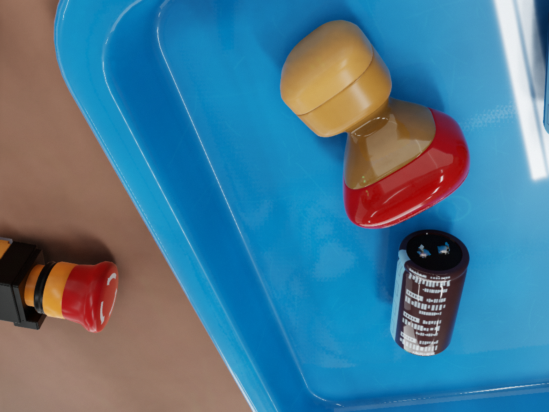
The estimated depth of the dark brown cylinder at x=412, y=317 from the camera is 27.0 centimetres.
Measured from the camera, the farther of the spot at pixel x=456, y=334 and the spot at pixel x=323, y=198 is the spot at pixel x=456, y=334.
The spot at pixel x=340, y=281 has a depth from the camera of 30.2 centimetres.
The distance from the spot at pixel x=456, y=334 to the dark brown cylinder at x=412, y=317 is 7.0 centimetres.
